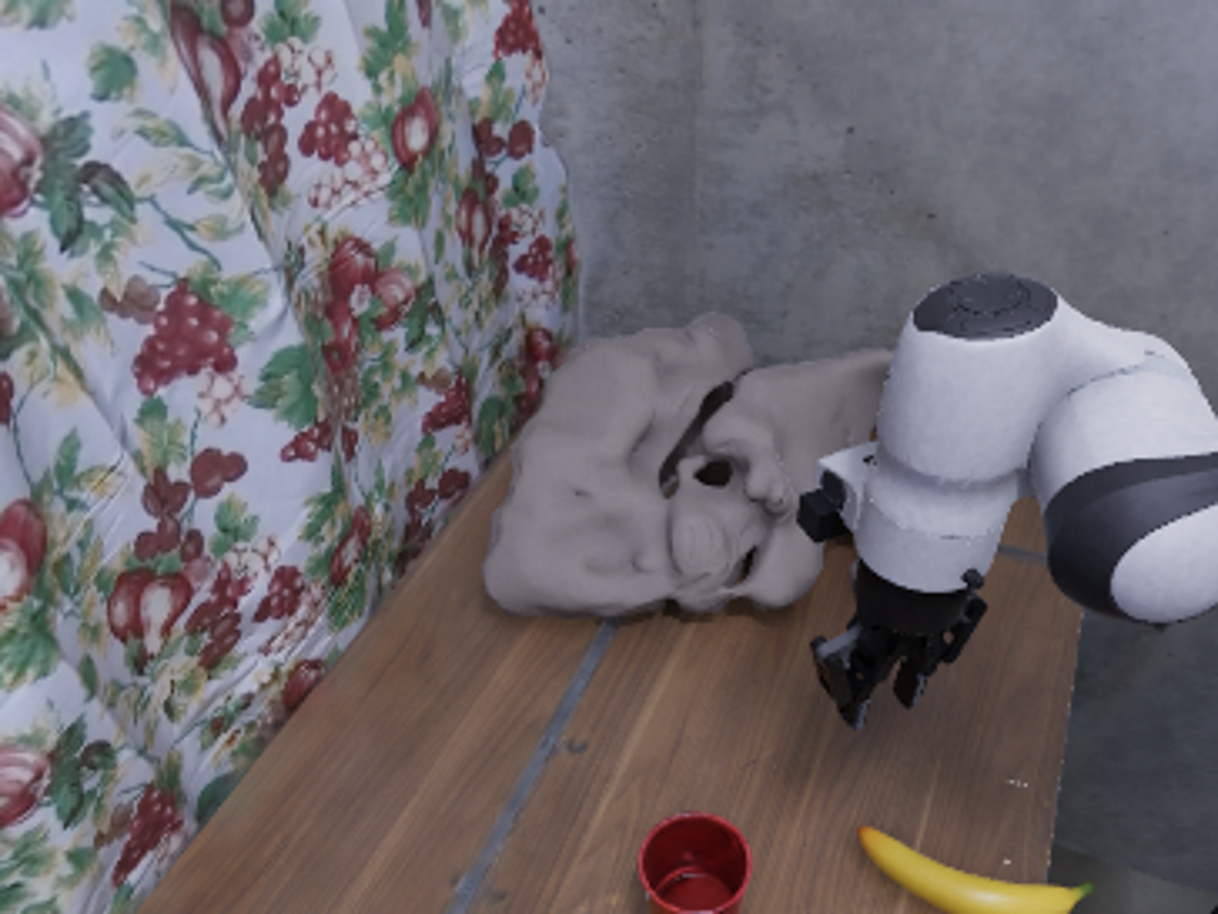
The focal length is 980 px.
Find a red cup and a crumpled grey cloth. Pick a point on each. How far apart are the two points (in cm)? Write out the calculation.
Red cup: at (694, 862), depth ~ 85.9 cm
Crumpled grey cloth: at (593, 534), depth ~ 106.0 cm
Gap in the image plane ~ 31.3 cm
Depth gap = 106.0 - 85.9 = 20.1 cm
Distance = sqrt(gap in the image plane**2 + depth gap**2) = sqrt(31.3**2 + 20.1**2) = 37.2 cm
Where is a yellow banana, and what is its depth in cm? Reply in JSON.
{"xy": [972, 898], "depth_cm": 80.7}
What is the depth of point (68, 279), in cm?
68.8
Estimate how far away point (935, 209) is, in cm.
113.7
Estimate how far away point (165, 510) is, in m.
0.80
